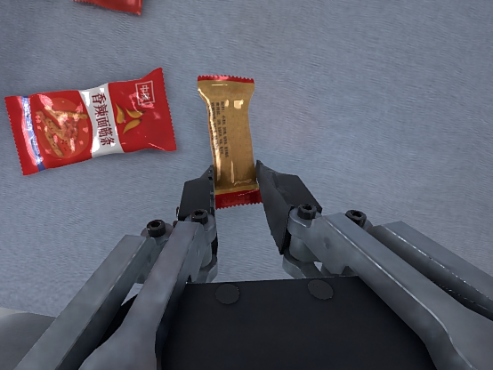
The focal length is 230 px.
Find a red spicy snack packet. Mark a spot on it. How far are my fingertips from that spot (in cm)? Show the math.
Where the fingertips would meet: at (234, 165), depth ≈ 13.3 cm
Red spicy snack packet: at (91, 122), depth ≈ 18.0 cm
Forward = object depth − fingertip depth = 18.0 − 13.3 = 4.7 cm
Right of the fingertips ≈ -10.9 cm
Down from the fingertips ≈ -4.2 cm
Distance = √(forward² + right² + down²) = √(4.7² + (-10.9)² + (-4.2)²) = 12.6 cm
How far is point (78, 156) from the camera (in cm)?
18.2
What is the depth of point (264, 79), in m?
0.184
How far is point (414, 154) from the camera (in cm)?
18.5
